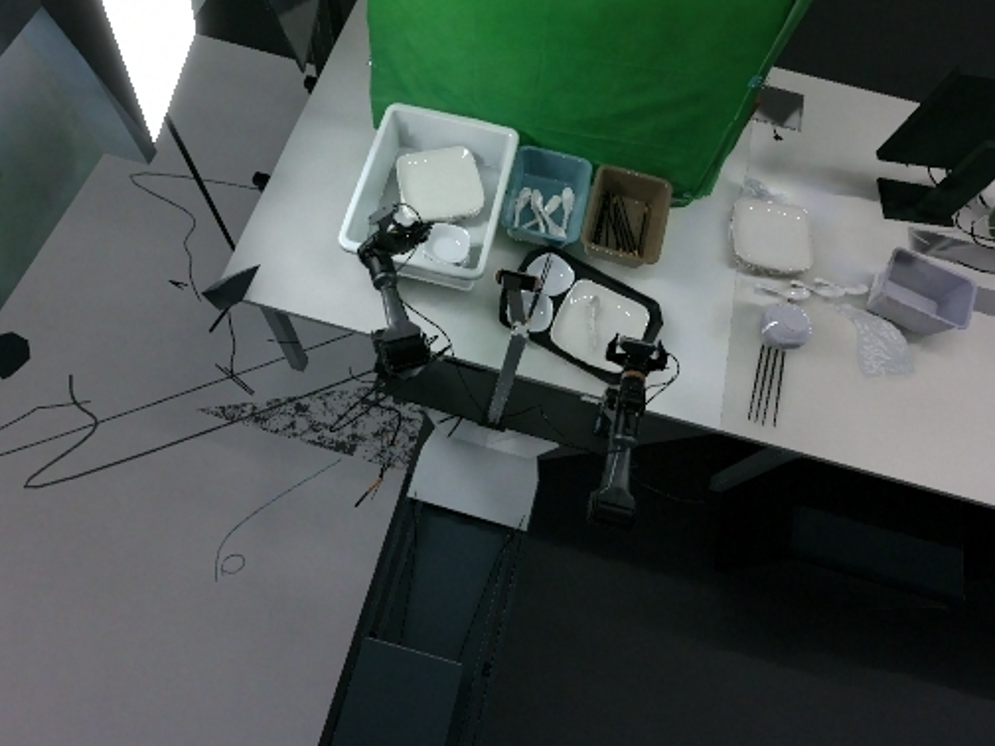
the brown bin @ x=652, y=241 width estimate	0.23 metres
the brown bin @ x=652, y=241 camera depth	1.86 metres
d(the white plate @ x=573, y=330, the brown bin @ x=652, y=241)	0.37 metres
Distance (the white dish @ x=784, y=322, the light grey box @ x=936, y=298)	0.53 metres
